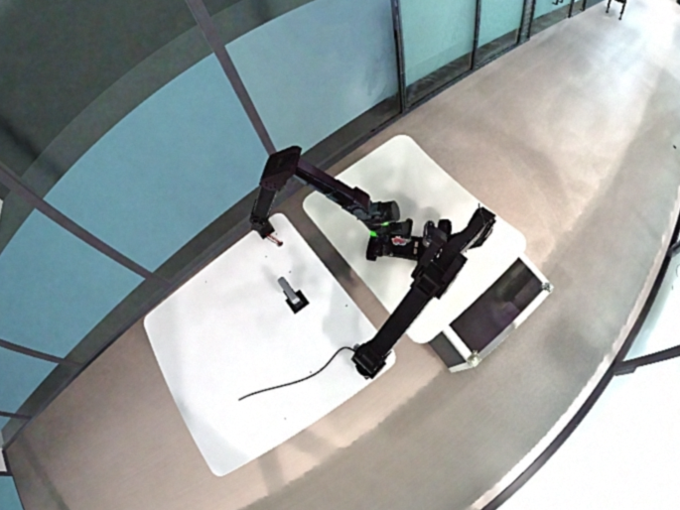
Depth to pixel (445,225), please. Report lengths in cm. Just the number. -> 93.3
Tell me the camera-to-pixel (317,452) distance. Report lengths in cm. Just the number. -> 143.8
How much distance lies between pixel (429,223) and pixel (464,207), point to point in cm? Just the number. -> 31.9
